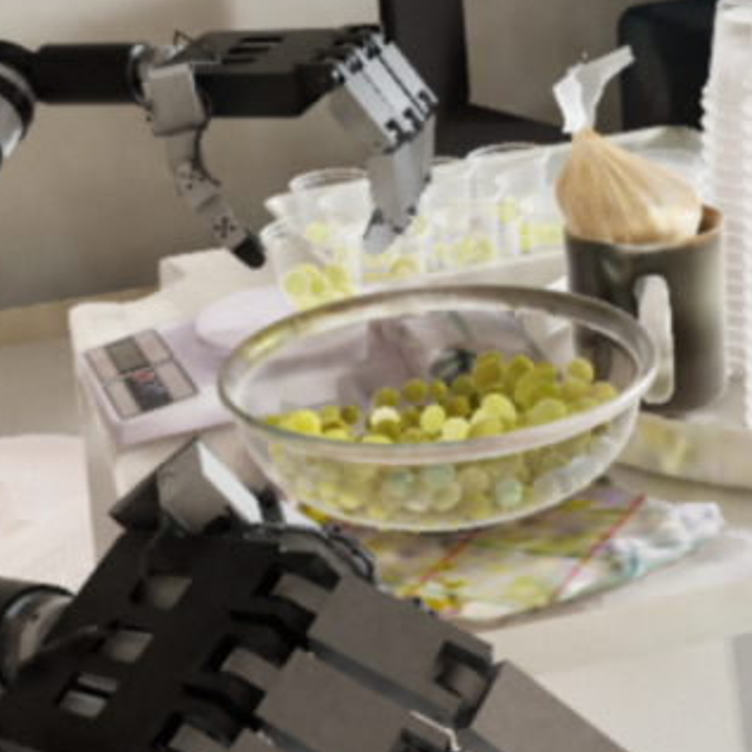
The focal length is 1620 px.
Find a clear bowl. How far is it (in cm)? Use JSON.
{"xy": [276, 366], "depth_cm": 106.6}
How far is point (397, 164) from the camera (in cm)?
113.2
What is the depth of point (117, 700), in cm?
58.0
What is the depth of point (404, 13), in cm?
289.6
